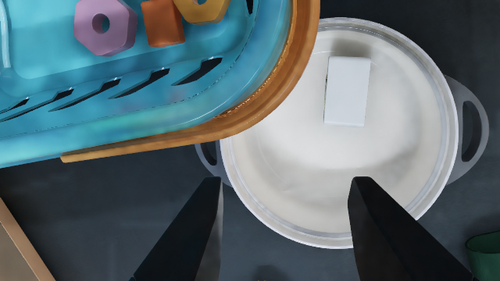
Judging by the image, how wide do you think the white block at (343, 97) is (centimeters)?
2 cm
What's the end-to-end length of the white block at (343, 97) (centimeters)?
4 cm
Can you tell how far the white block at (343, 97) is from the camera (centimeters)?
21 cm
